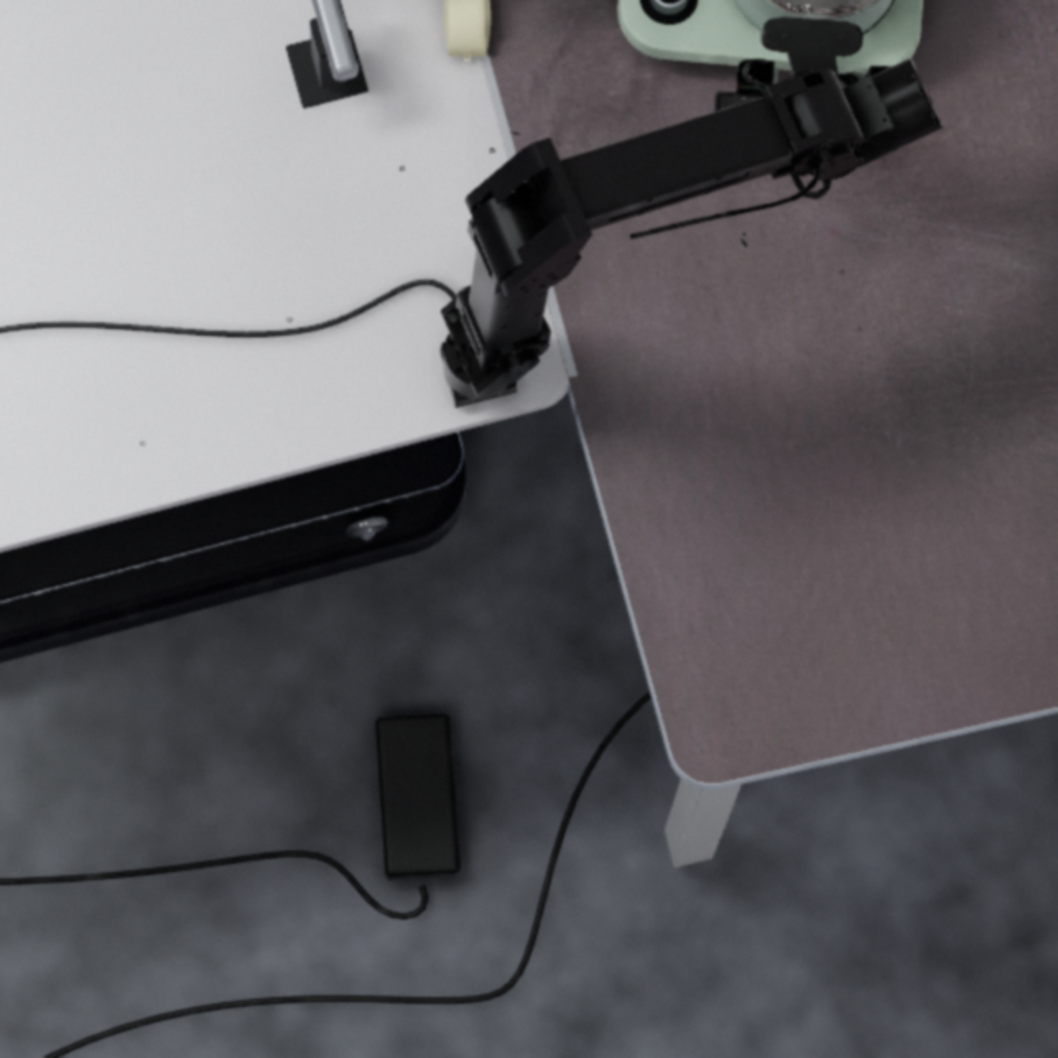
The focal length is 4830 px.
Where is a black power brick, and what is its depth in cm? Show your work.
Position in the image: (408, 833)
Edges: (412, 716), (423, 878)
Span in the image = sqrt((423 - 412)^2 + (878 - 716)^2) = 162 px
Physical span: about 16.1 cm
Depth = focal length * physical span / span in the image = 4830 * 16.1 / 162 = 480.0 cm
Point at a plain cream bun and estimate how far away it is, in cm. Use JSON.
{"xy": [463, 18], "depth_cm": 420.5}
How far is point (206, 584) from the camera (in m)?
4.764
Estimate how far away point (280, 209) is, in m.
4.203
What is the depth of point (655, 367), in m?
4.150
